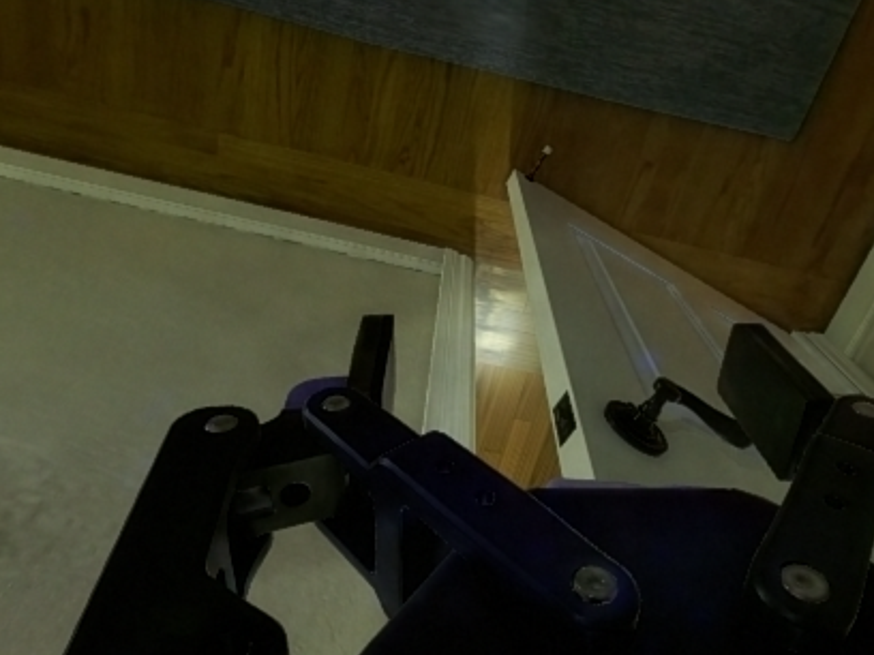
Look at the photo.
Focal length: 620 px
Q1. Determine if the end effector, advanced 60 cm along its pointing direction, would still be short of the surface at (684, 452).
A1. No

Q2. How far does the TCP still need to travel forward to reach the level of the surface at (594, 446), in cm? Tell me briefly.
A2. Estimated 23.7 cm.

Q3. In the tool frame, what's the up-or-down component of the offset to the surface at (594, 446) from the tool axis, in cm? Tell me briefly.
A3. Go 22.3 cm down.

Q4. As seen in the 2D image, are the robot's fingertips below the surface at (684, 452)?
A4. No.

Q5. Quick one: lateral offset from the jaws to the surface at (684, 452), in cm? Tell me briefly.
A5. Maybe 17.9 cm right.

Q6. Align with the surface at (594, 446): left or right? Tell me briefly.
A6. Going by the photo, right.

